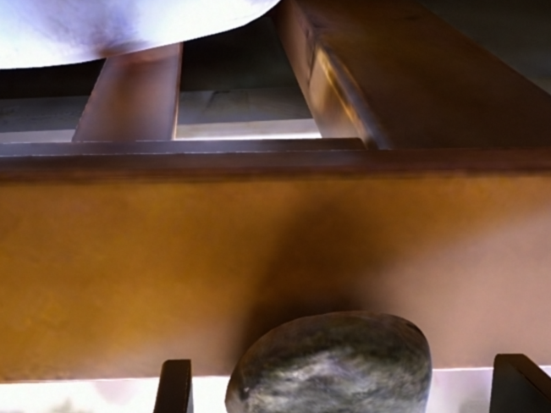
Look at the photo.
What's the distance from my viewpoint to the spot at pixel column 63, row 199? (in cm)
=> 15.0cm.
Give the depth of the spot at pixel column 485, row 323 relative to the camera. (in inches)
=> 7.1in.
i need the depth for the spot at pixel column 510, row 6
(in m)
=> 0.876m.
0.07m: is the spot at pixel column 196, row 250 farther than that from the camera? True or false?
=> True.
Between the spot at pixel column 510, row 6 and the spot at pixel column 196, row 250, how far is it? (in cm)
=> 83.1cm.
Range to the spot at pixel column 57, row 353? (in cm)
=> 17.1cm.
